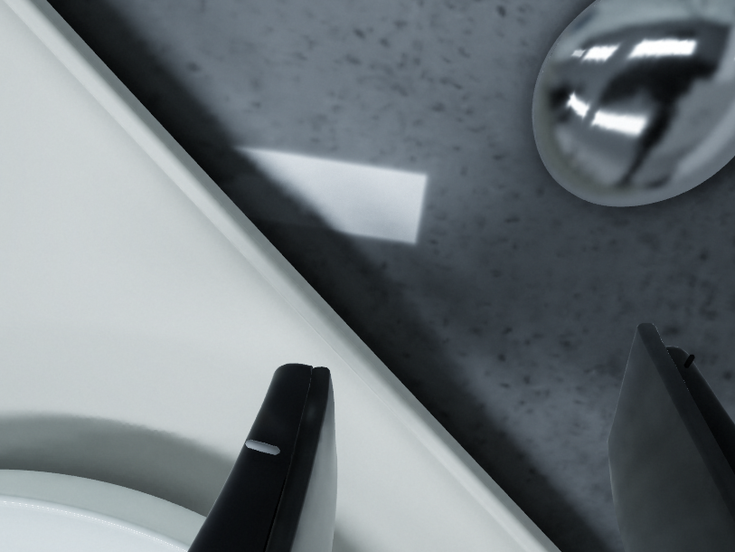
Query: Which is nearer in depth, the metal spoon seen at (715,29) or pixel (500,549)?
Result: the metal spoon seen at (715,29)
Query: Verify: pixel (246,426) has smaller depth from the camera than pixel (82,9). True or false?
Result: false
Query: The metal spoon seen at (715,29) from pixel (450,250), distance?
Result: approximately 2.4 inches
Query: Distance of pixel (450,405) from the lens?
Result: approximately 6.6 inches
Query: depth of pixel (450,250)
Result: approximately 6.1 inches
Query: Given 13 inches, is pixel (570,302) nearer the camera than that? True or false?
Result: true
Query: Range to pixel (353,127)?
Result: approximately 5.8 inches
